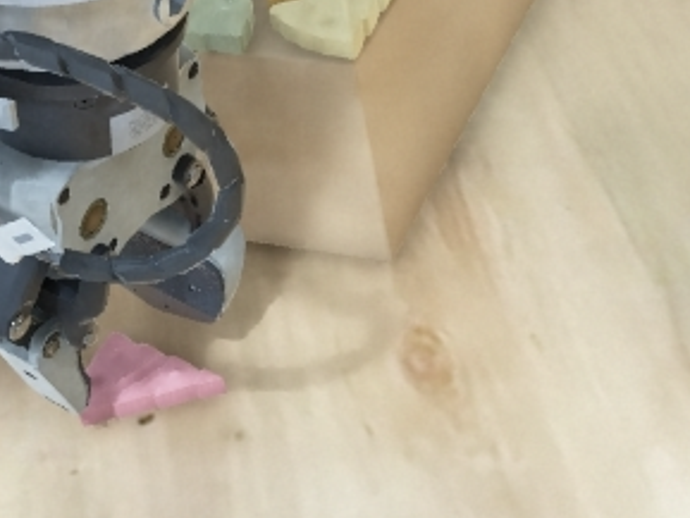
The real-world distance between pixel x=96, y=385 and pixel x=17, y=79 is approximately 165 millimetres.
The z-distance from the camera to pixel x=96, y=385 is 540 millimetres.
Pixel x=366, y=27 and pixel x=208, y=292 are 100 millimetres apart.
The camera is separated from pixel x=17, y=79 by 401 millimetres.
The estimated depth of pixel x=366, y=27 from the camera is 522 millimetres.
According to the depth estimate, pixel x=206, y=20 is 533 millimetres from the camera.
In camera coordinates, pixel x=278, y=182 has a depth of 564 millimetres.
